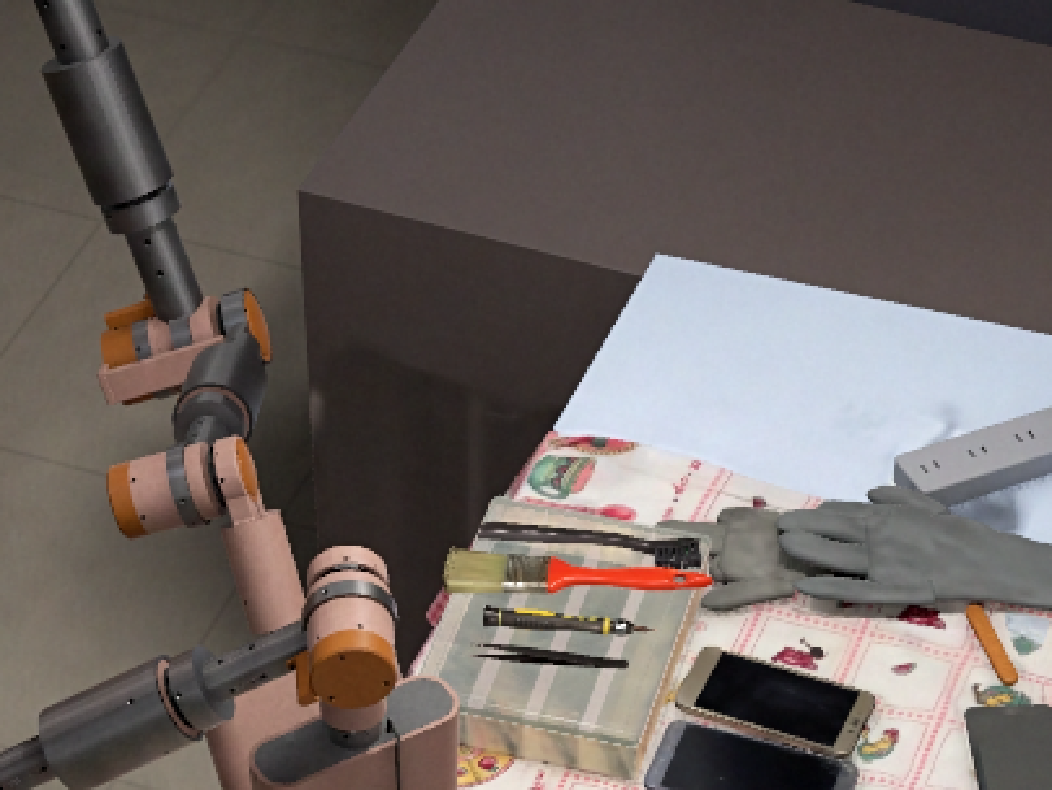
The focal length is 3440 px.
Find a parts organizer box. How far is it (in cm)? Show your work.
Location: (598, 705)
Opposite edges: (433, 637), (669, 685)
Apparent size = √((669 − 433)² + (685 − 637)²) = 241 px
True size ≈ 19.0 cm
Depth = focal length × true size / apparent size = 3440 × 19.0 / 241 = 271.2 cm
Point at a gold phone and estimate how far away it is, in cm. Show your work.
Location: (845, 715)
Opposite edges: (687, 675), (864, 728)
Apparent size = √((864 − 687)² + (728 − 675)²) = 185 px
True size ≈ 14.8 cm
Depth = focal length × true size / apparent size = 3440 × 14.8 / 185 = 275.2 cm
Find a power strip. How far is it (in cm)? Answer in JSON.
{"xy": [967, 479], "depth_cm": 288.0}
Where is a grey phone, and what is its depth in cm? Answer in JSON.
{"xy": [1006, 752], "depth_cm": 267.8}
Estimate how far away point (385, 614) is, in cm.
211.7
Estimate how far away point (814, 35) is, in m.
3.39
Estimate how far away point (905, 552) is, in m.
2.81
